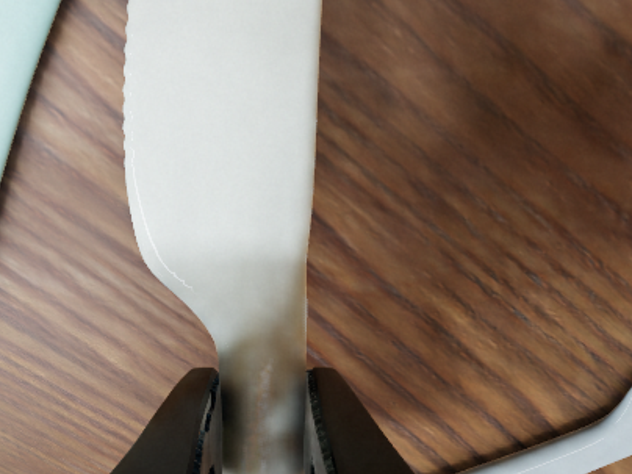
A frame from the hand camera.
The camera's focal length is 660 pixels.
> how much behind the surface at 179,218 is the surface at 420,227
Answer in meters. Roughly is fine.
~0.06 meters.
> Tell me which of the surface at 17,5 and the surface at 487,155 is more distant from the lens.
The surface at 487,155.
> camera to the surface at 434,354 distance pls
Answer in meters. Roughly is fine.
~0.15 meters.
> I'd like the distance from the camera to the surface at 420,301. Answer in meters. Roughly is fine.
~0.15 meters.
